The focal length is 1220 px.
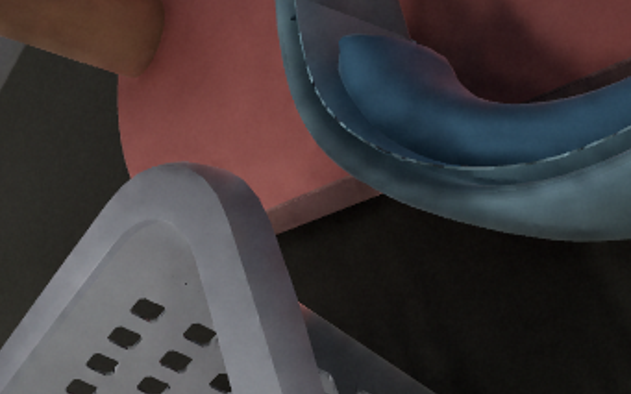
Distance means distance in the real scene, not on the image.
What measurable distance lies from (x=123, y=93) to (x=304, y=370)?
0.917 ft

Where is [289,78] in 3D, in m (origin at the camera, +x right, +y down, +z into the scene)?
(-0.006, -0.027, 0.278)

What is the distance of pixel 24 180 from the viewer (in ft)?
1.94

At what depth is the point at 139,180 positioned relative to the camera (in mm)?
246

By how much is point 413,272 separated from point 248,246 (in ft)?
0.42

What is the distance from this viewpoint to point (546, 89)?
0.27m

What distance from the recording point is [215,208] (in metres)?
0.22

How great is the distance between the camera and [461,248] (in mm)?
320

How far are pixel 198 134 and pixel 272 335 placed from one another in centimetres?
20.9

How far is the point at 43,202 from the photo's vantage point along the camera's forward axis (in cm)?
56.4

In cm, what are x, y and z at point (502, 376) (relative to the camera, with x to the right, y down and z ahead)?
(4.5, 4.4, 29.6)

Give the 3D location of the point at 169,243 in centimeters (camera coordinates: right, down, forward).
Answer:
(-3.0, 0.9, 24.9)

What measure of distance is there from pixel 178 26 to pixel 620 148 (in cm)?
24.9

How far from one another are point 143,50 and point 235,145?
0.262 feet

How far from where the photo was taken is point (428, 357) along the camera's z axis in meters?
0.32

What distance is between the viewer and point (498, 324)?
302 mm

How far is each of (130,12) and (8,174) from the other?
0.678ft

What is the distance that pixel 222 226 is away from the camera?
0.705ft
